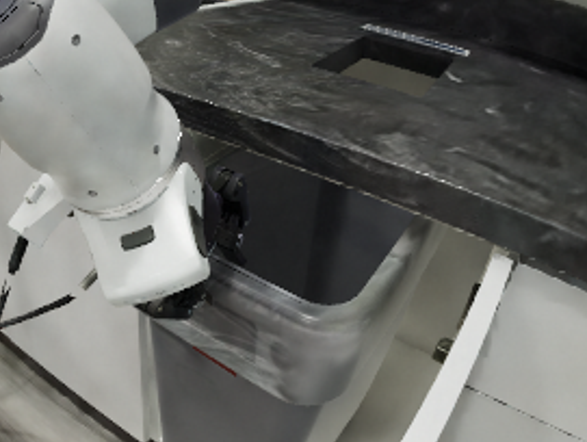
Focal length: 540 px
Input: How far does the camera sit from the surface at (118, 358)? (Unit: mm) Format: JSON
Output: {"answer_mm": 889}
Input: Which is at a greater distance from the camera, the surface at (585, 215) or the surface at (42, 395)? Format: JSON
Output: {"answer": "surface at (42, 395)"}
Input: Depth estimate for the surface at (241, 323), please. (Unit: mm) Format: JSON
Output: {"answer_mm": 476}
